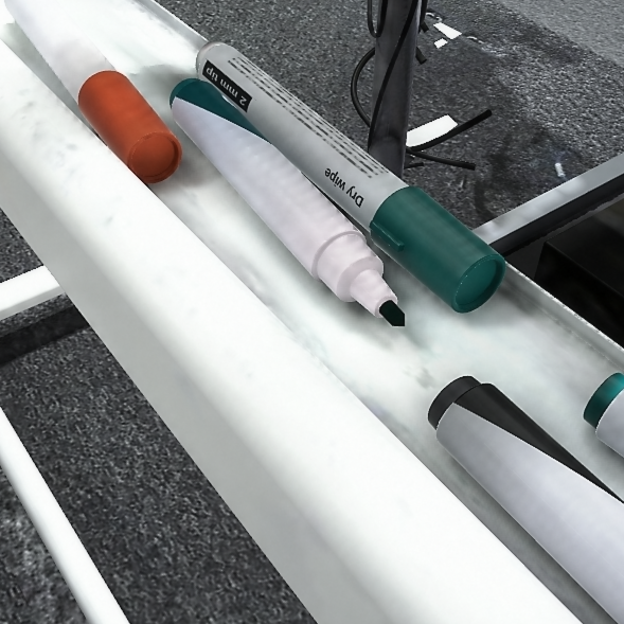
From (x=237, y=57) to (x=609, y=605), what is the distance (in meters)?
0.207

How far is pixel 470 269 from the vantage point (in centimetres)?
21.1

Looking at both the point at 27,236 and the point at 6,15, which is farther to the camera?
the point at 6,15

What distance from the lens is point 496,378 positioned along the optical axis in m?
0.207

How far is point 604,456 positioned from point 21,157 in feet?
0.575

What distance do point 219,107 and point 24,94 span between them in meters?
0.059

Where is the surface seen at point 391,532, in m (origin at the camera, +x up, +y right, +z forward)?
(-0.039, 0.014, 0.150)

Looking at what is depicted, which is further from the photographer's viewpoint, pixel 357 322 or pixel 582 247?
pixel 582 247

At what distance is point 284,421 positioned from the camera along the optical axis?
16.8 centimetres

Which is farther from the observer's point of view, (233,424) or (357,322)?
(357,322)

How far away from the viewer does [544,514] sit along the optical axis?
16.4 cm

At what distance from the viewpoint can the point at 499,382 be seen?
8.11 inches

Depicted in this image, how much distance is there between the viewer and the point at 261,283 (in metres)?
0.231

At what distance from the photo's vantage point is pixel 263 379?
174 mm

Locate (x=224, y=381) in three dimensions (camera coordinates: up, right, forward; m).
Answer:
(-0.015, -0.019, 0.179)

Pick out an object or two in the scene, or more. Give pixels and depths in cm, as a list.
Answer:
- white marker (47, 19): 30.5 cm
- uncapped marker (288, 190): 23.3 cm

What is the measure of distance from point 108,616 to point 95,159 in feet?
2.171

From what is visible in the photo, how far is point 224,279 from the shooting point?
0.197 meters
